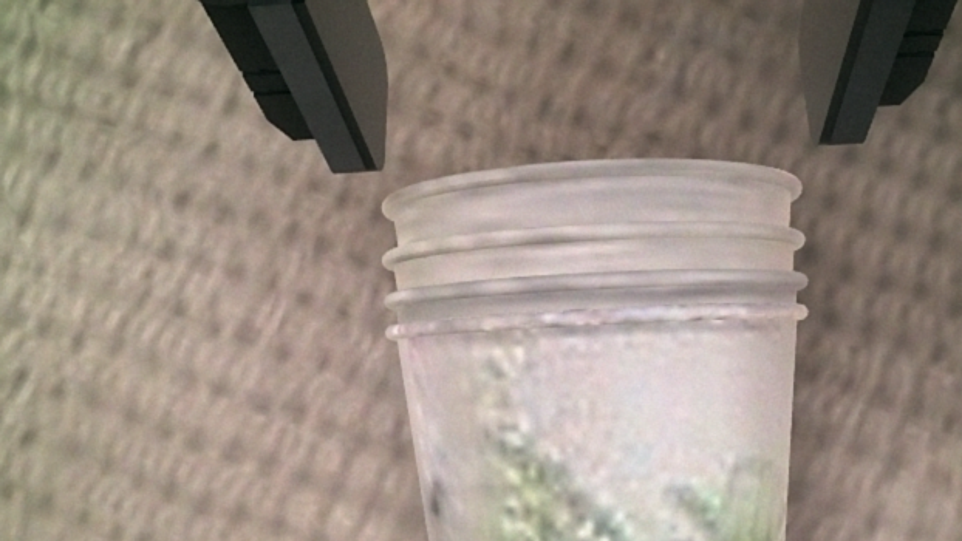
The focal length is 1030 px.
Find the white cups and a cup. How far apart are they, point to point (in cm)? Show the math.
White cups: at (659, 415), depth ≈ 14.6 cm
Cup: at (701, 288), depth ≈ 14.6 cm
Offset across the image ≈ 1.9 cm
Depth offset = 14.6 − 14.6 = 0.0 cm
Distance = √(offset across the image² + depth offset²) = √(1.9² + 0.0²) = 1.9 cm
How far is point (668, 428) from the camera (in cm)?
14.6
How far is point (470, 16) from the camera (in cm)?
22.1
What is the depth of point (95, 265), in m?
0.22
